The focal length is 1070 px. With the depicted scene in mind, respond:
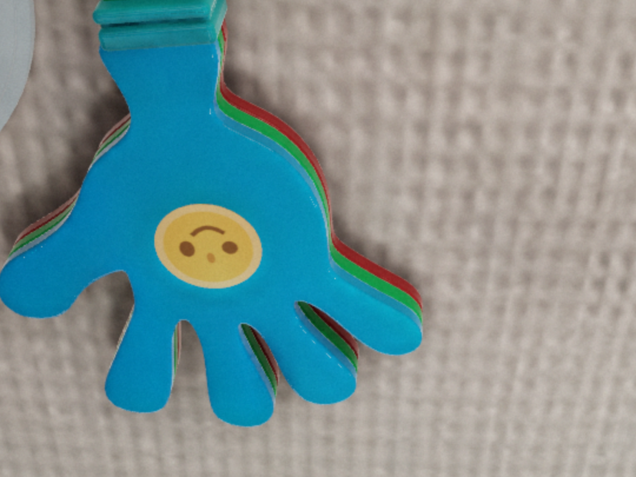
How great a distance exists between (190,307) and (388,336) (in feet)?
0.208

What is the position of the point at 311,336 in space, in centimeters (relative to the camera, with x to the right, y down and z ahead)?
(-0.2, 3.2, 34.8)

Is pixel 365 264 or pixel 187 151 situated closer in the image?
pixel 187 151

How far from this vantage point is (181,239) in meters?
0.327

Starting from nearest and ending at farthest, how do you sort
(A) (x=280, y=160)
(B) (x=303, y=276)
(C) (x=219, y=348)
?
(A) (x=280, y=160), (B) (x=303, y=276), (C) (x=219, y=348)

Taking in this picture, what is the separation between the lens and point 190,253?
331mm

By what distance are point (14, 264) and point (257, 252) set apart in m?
0.075

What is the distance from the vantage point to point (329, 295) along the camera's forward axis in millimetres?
336

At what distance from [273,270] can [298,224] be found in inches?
0.78

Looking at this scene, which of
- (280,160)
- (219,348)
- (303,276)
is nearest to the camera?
(280,160)

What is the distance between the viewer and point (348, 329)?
13.56 inches

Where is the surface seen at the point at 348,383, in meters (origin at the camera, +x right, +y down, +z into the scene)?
(0.010, 0.049, 0.359)

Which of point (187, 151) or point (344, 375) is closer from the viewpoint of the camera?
point (187, 151)

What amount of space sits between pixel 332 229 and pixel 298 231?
2.2cm

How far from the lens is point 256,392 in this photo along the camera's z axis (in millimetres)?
366

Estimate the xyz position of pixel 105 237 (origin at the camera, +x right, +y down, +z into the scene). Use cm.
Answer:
(-6.3, 0.0, 33.0)

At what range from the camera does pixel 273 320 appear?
1.132 feet

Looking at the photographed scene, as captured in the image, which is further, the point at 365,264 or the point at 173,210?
the point at 365,264

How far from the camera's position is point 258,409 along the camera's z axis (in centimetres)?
37.1

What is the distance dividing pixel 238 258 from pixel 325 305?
3.2 centimetres

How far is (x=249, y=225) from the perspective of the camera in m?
0.322

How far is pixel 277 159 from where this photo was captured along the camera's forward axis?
0.307 m

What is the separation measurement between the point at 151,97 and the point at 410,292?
10.7cm
